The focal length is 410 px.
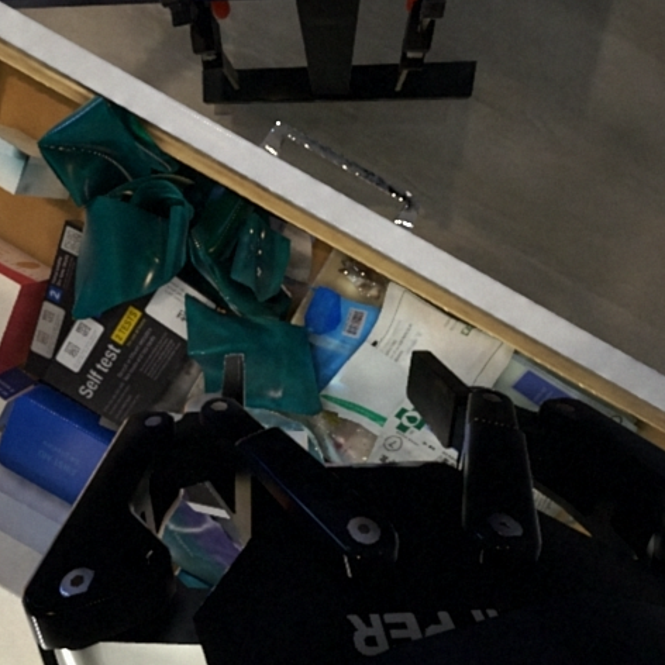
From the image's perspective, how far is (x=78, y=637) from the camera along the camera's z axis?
2.26 inches

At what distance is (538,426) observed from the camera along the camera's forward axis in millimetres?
131

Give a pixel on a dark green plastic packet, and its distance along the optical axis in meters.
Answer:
[190, 221], 0.357 meters

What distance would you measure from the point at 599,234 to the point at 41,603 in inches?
51.27

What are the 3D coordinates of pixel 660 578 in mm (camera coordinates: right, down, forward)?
(55, 43, 82)

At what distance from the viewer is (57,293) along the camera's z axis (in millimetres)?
370

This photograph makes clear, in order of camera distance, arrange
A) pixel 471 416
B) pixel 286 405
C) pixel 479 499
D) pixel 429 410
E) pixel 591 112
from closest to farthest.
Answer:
pixel 479 499 → pixel 471 416 → pixel 429 410 → pixel 286 405 → pixel 591 112

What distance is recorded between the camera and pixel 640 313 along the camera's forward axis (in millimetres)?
1198

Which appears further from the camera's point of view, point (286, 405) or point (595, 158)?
point (595, 158)

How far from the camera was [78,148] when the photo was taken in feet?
0.998

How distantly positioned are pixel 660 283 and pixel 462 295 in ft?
3.656

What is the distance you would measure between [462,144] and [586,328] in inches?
22.84

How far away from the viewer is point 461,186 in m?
1.092

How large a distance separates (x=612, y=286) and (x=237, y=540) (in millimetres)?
1130

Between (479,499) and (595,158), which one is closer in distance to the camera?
(479,499)

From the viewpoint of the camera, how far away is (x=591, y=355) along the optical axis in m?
0.323

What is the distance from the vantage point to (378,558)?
0.228 feet

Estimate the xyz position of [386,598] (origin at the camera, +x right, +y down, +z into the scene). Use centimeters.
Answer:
(0.8, 4.4, 7.0)
